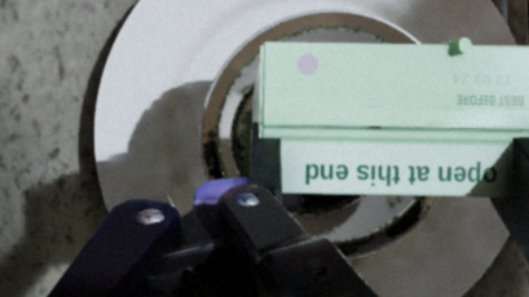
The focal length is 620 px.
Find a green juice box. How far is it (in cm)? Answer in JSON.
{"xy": [462, 94], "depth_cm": 14.9}
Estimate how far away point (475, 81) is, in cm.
14.9
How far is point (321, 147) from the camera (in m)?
0.149
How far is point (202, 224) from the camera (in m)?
0.124
